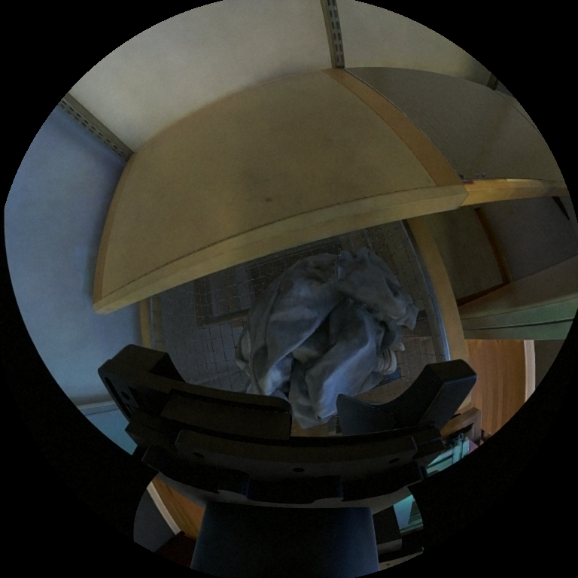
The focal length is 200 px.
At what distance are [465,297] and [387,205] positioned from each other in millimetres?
1336

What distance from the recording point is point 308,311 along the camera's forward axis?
0.31 m

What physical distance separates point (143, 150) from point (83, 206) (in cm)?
20.7

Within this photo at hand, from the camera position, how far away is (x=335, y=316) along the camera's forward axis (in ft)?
1.08

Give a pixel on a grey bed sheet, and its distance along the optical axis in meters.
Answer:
(330, 351), 0.278 meters

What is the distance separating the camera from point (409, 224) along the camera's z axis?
0.937 ft

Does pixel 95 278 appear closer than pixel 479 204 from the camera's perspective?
Yes

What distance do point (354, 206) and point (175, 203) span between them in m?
0.23

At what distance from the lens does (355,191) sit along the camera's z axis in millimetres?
180

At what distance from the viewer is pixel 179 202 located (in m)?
0.24

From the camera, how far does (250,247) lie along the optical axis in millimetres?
197

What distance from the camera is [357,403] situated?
103mm

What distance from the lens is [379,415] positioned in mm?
75

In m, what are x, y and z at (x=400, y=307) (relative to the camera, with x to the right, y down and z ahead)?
(0.165, 0.027, 0.271)

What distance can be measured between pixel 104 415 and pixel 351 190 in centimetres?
50.1

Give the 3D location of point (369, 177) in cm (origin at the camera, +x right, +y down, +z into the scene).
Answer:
(8.5, -11.6, 18.0)

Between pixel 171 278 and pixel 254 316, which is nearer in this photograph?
pixel 171 278

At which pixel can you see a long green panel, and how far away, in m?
(479, 333), 0.418 m

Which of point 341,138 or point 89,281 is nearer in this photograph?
point 341,138
